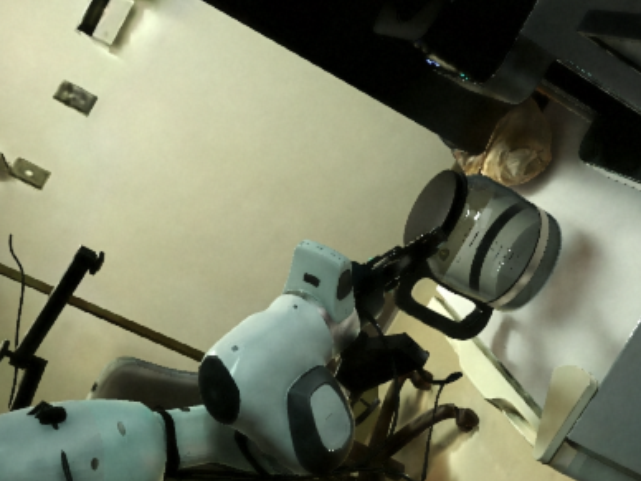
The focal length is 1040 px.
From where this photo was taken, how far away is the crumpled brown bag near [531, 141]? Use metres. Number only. 1.4
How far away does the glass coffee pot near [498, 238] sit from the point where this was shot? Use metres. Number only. 1.2
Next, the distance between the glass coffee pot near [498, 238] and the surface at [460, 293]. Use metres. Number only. 0.1
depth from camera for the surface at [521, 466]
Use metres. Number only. 2.7
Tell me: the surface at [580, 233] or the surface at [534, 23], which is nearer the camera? surface at [534, 23]
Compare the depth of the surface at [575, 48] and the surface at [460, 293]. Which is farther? surface at [460, 293]
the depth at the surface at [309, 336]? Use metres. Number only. 1.1
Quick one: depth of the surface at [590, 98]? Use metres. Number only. 1.2
